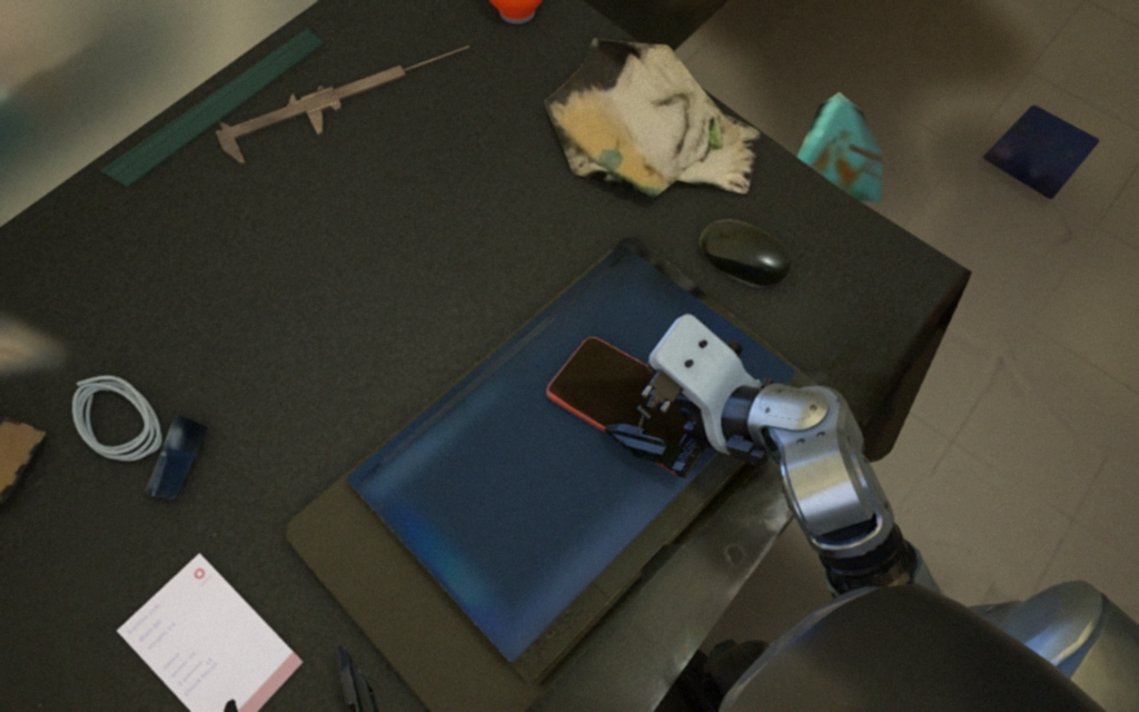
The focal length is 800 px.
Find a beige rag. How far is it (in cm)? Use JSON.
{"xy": [647, 136], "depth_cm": 88.5}
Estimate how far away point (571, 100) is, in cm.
93.4
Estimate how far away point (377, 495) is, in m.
0.699
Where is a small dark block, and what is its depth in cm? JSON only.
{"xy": [191, 437], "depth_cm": 75.0}
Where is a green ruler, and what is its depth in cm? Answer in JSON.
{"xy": [128, 170], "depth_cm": 89.8}
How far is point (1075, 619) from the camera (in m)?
0.377
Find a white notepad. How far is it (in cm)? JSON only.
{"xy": [211, 663], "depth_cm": 67.5}
